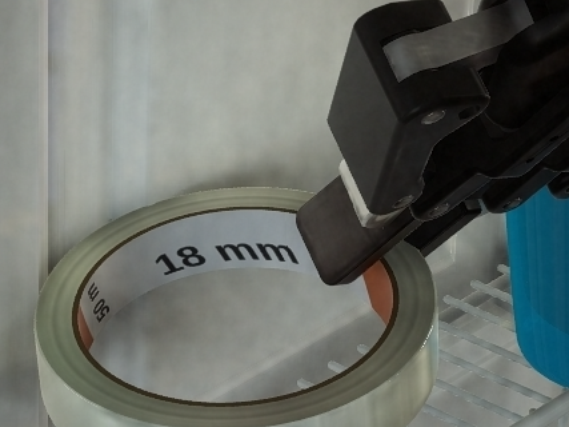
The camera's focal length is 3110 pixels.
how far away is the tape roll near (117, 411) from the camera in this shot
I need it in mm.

728

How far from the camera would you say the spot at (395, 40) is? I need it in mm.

685

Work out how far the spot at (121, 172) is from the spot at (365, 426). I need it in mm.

104

